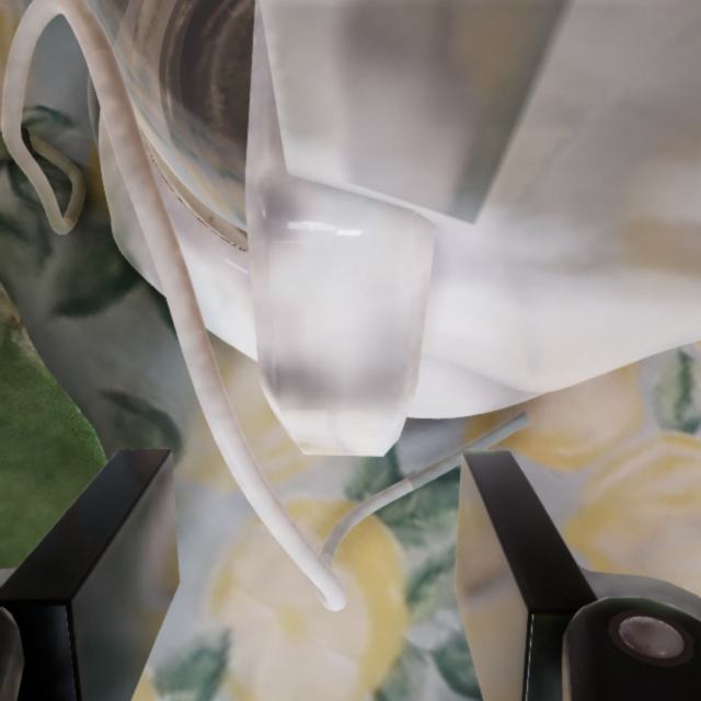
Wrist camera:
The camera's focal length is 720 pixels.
Query: what is distance of the spot at pixel (459, 676) to the camera
Report lengths in inches. Digits only.
Result: 10.1
Query: what is distance of the spot at pixel (89, 581) to the camera
Report lengths in inches. Digits only.
Result: 2.6
Query: what is distance of the spot at pixel (96, 571) to the camera
Report lengths in inches. Digits only.
Result: 2.7
Query: what is distance of the spot at pixel (80, 231) to the camera
Report lengths in inches. Digits only.
Result: 11.3
Query: what is distance of the spot at pixel (382, 217) to the camera
Report lengths in inches. Digits only.
Result: 3.5
Query: what is distance of the spot at pixel (393, 333) to the camera
Report lengths in inches. Digits only.
Result: 4.0
Query: Give the 3D distance separating the spot at pixel (382, 217) and the spot at pixel (301, 679). Report lengths in inches. Digits only.
Result: 8.5
